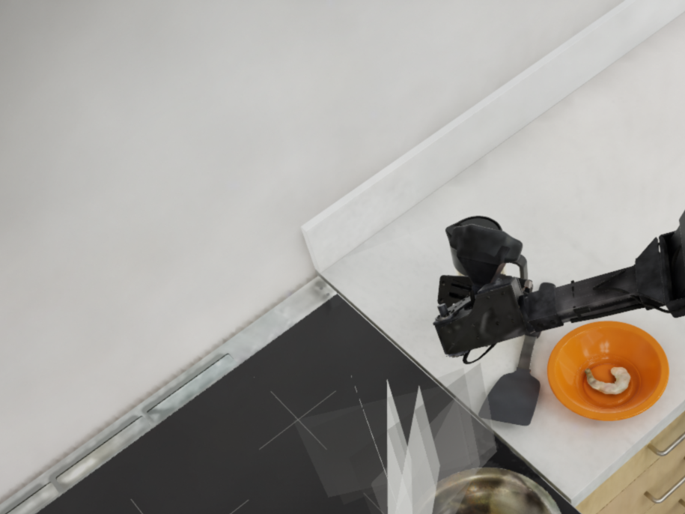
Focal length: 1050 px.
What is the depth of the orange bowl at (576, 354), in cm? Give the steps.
True size ≈ 17.1 cm
Opposite edges: (547, 370), (669, 370)
Size in pixels = 669 - 547 = 122 px
Depth = focal length · true size / size in pixels = 1050 · 17.1 / 122 = 147.2 cm
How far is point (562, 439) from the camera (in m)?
1.489
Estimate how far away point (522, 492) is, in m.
1.419
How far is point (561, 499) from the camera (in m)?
1.433
